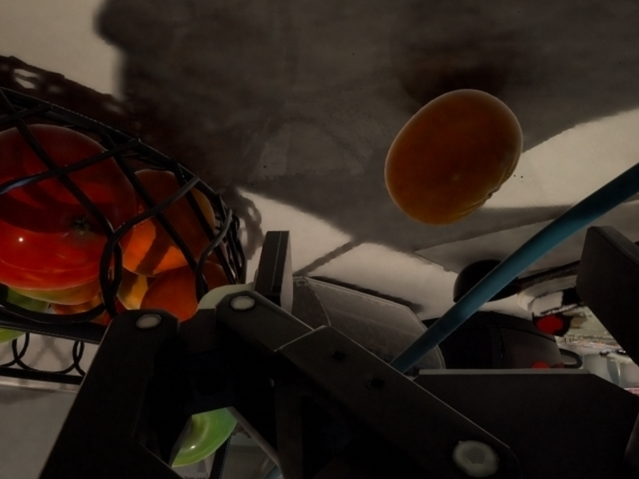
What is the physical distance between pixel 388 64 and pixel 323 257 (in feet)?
0.76

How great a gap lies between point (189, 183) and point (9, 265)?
81 mm

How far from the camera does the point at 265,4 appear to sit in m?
0.18

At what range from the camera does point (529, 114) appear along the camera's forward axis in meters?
0.23

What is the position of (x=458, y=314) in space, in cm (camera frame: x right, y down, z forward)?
(6.2, 3.3, 24.7)

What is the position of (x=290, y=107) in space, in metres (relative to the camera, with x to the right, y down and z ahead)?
(-0.013, -0.056, 0.233)

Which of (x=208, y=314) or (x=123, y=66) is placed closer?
(x=208, y=314)

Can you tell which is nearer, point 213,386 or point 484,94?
point 213,386

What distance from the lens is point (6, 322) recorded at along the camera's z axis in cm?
16.3

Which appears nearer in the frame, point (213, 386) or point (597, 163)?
point (213, 386)

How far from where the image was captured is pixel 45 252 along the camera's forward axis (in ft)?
0.67

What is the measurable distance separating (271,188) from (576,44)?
171 millimetres

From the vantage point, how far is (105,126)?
0.724 ft

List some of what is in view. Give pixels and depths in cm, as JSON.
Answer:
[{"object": "orange", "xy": [464, 142], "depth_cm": 18.5}]

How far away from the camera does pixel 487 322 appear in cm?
52.2

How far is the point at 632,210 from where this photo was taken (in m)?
0.30

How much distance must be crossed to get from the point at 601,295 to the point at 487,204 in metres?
0.17

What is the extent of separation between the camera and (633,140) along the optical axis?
0.782ft
